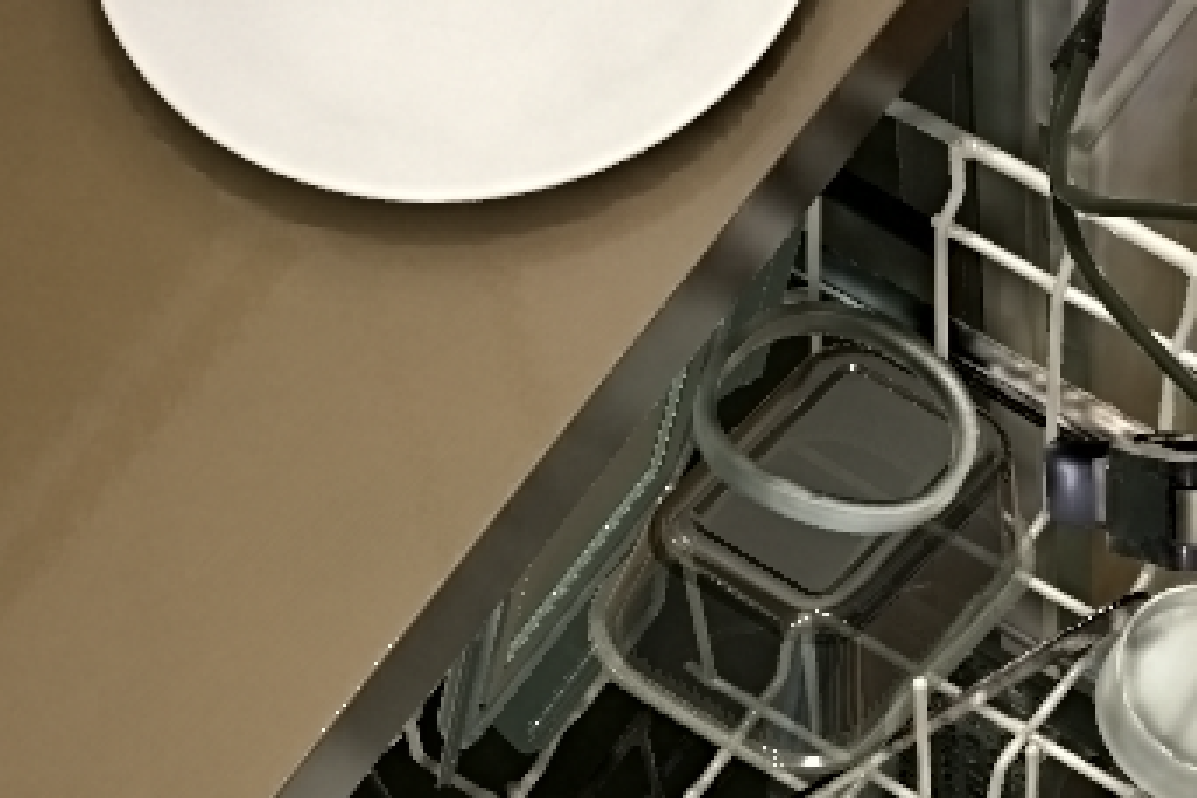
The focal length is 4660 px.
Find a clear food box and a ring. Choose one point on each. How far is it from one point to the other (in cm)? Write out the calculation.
Clear food box: pixel (705, 568), depth ≈ 142.8 cm
Ring: pixel (932, 369), depth ≈ 148.3 cm
Offset in the image plane ≈ 9.6 cm
Depth offset = 148.3 - 142.8 = 5.5 cm
Distance = √(offset in the image plane² + depth offset²) = √(9.6² + 5.5²) = 11.1 cm
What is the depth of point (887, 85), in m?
1.265
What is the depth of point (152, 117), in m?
1.237
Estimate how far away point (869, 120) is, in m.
1.267
